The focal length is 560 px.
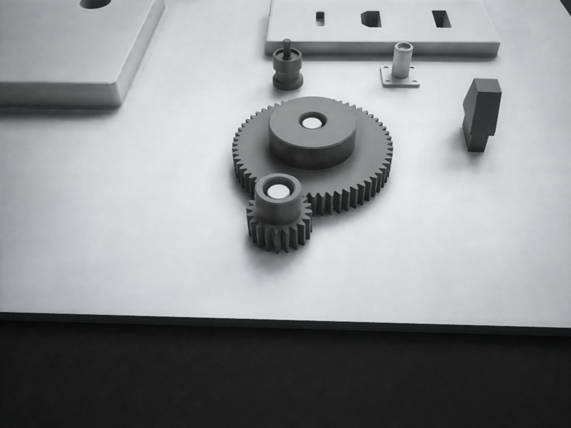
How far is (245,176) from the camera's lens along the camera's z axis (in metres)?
0.207

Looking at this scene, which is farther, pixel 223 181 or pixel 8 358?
pixel 223 181

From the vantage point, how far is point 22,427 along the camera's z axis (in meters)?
0.156

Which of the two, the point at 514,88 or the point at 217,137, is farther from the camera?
the point at 514,88

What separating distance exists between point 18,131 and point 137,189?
0.071 m

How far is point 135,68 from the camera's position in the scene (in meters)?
0.273

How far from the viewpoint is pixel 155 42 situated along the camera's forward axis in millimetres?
298

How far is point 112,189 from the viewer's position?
0.710 ft

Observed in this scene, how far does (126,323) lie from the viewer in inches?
7.01

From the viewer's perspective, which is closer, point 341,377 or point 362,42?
point 341,377

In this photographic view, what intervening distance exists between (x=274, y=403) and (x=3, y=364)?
3.31 inches

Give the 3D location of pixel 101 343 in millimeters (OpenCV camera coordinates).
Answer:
(-58, 41, 174)

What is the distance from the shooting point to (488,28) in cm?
28.5

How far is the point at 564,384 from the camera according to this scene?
16.2 centimetres

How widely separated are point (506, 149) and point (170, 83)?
0.512 ft

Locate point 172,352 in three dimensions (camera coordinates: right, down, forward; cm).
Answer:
(-3.5, 4.3, 17.2)

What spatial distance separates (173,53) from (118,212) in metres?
0.117
